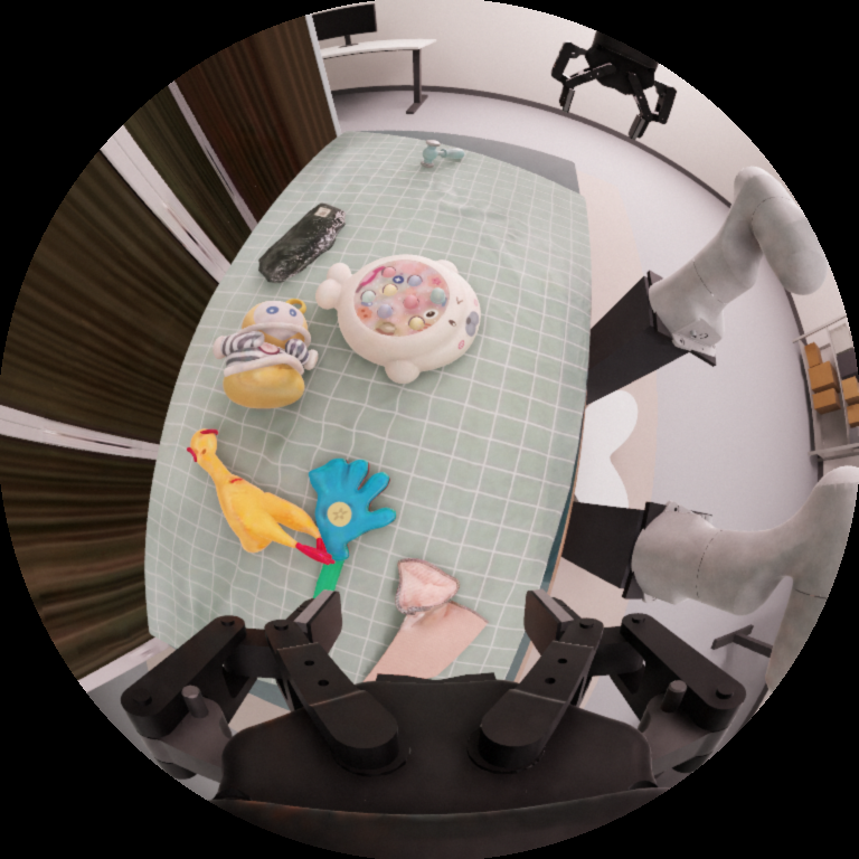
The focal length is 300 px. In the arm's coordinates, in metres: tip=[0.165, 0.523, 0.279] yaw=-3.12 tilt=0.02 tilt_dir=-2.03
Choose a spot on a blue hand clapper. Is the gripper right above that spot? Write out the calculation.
Blue hand clapper: pixel (350, 501)
Spot straight below the gripper: (429, 522)
Offset right in the image ≈ -0.106 m
Offset up in the image ≈ 0.029 m
Image right, in the arm's axes = (cos(yaw), sin(yaw)) = (cos(-3.12), sin(-3.12)) = (-1.000, -0.022)
Image up, in the arm's axes = (-sin(yaw), cos(yaw)) = (0.022, -1.000)
Move = offset right * image right + offset up * image up = -0.106 * (-1.000, -0.022) + 0.029 * (0.022, -1.000) = (0.107, -0.027) m
New position = tip + move = (0.165, 0.523) + (0.107, -0.027) = (0.272, 0.496) m
Distance to move = sqrt(0.107^2 + (-0.027)^2) = 0.110 m
Lined up (within 0.02 m)? 0.110 >= 0.02, so no
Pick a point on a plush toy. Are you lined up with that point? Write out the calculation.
Plush toy: pixel (276, 370)
Spot straight below the gripper: (429, 522)
Offset right in the image ≈ -0.202 m
Offset up in the image ≈ 0.197 m
Image right, in the arm's axes = (cos(yaw), sin(yaw)) = (cos(-3.12), sin(-3.12)) = (-1.000, -0.022)
Image up, in the arm's axes = (-sin(yaw), cos(yaw)) = (0.022, -1.000)
Move = offset right * image right + offset up * image up = -0.202 * (-1.000, -0.022) + 0.197 * (0.022, -1.000) = (0.206, -0.193) m
New position = tip + move = (0.165, 0.523) + (0.206, -0.193) = (0.371, 0.330) m
Distance to move = sqrt(0.206^2 + (-0.193)^2) = 0.282 m
Lined up (within 0.02 m)? 0.282 >= 0.02, so no
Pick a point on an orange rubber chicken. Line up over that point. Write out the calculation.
Orange rubber chicken: pixel (256, 534)
Spot straight below the gripper: (429, 522)
Offset right in the image ≈ -0.235 m
Offset up in the image ≈ -0.021 m
Image right, in the arm's axes = (cos(yaw), sin(yaw)) = (cos(-3.12), sin(-3.12)) = (-1.000, -0.022)
Image up, in the arm's axes = (-sin(yaw), cos(yaw)) = (0.022, -1.000)
Move = offset right * image right + offset up * image up = -0.235 * (-1.000, -0.022) + (-0.021) * (0.022, -1.000) = (0.235, 0.026) m
New position = tip + move = (0.165, 0.523) + (0.235, 0.026) = (0.400, 0.549) m
Distance to move = sqrt(0.235^2 + 0.026^2) = 0.236 m
Already lined up (within 0.02 m)? 0.236 >= 0.02, so no
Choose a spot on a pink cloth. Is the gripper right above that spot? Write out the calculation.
Pink cloth: pixel (426, 630)
Spot straight below the gripper: (429, 522)
Offset right in the image ≈ -0.004 m
Offset up in the image ≈ -0.153 m
Image right, in the arm's axes = (cos(yaw), sin(yaw)) = (cos(-3.12), sin(-3.12)) = (-1.000, -0.022)
Image up, in the arm's axes = (-sin(yaw), cos(yaw)) = (0.022, -1.000)
Move = offset right * image right + offset up * image up = -0.004 * (-1.000, -0.022) + (-0.153) * (0.022, -1.000) = (0.001, 0.153) m
New position = tip + move = (0.165, 0.523) + (0.001, 0.153) = (0.166, 0.676) m
Distance to move = sqrt(0.001^2 + 0.153^2) = 0.153 m
Lined up (within 0.02 m)? 0.153 >= 0.02, so no
